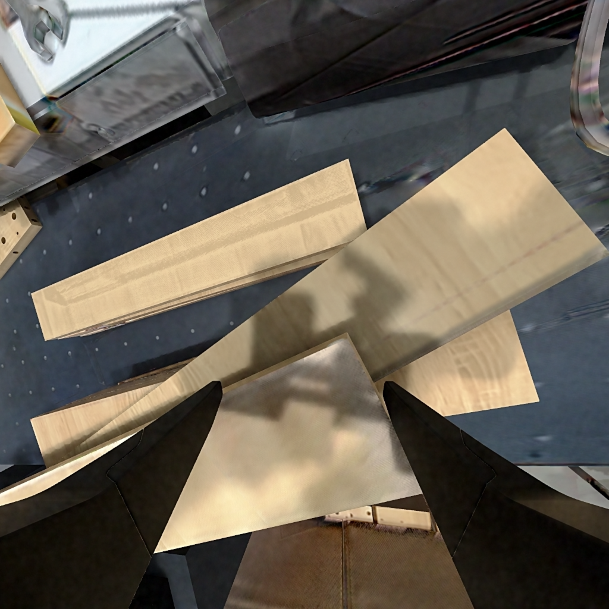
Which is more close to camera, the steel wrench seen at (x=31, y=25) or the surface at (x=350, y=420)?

The surface at (x=350, y=420) is nearer the lens.

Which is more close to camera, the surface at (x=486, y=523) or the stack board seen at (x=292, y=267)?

The surface at (x=486, y=523) is nearer the lens.

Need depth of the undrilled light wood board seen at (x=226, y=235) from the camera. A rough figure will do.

I'd estimate 24 cm.

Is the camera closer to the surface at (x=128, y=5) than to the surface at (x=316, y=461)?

No.

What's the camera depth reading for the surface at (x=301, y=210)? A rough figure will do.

Approximately 22 cm.

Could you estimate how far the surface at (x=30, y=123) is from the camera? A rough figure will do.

The surface at (x=30, y=123) sits about 23 cm away.

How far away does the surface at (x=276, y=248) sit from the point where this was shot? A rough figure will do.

23 cm from the camera.

